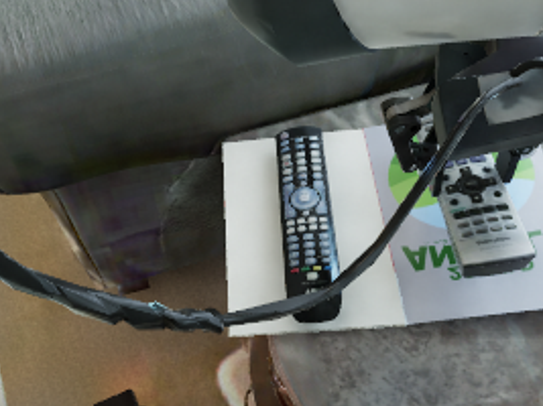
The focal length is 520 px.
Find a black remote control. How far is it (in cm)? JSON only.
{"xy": [295, 145], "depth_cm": 51.6}
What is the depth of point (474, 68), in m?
0.259
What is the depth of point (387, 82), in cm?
56.4
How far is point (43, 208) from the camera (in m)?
1.304
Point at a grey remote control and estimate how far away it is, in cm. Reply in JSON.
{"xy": [464, 187], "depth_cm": 42.5}
